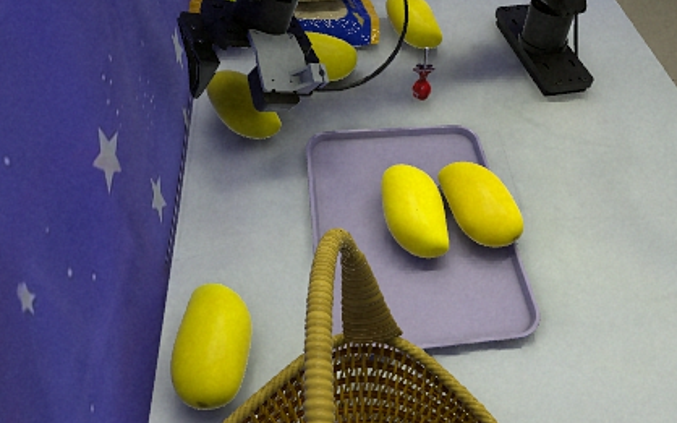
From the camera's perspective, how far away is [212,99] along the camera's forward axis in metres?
0.68

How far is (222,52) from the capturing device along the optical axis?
808mm

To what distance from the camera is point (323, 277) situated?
233 millimetres

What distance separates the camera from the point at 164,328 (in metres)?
0.53

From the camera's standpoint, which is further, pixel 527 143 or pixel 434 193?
pixel 527 143

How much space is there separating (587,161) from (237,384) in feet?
1.58

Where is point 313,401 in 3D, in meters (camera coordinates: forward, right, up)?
(0.188, -0.008, -0.064)

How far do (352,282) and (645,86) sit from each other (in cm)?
62.0

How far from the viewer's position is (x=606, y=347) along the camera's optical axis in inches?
19.68

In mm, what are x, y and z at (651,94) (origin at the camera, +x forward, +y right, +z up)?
(748, 439, 164)

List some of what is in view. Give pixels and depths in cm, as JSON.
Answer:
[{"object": "wicker handbasket", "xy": [360, 284], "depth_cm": 37.0}, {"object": "yellow mango", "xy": [217, 321], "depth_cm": 46.9}]

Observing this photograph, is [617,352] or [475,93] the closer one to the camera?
[617,352]

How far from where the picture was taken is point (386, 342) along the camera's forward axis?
1.388ft

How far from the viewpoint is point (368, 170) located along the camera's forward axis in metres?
0.65

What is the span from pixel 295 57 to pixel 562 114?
1.205 ft

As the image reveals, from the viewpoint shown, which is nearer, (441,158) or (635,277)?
(635,277)

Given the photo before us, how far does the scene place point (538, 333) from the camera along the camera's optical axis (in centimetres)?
51.2

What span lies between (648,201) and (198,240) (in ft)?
1.66
